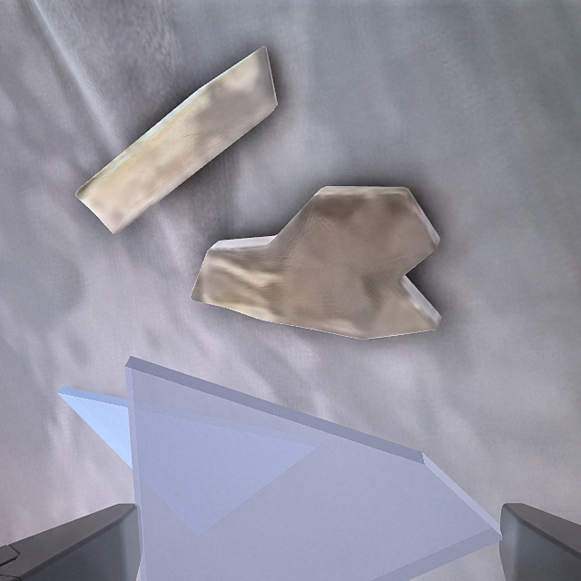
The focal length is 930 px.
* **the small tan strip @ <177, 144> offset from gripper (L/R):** 3.4 cm left
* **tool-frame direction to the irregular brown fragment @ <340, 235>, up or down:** up
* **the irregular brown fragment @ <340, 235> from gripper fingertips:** 6.3 cm
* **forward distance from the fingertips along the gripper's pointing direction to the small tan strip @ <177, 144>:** 5.5 cm
